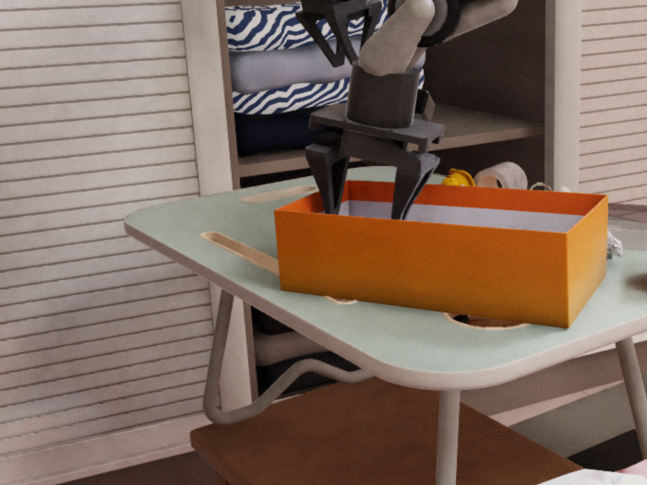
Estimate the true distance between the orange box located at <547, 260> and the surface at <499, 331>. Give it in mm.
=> 62
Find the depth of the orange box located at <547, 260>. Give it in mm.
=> 649
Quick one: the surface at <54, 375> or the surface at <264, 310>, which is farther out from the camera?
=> surface at <54, 375>
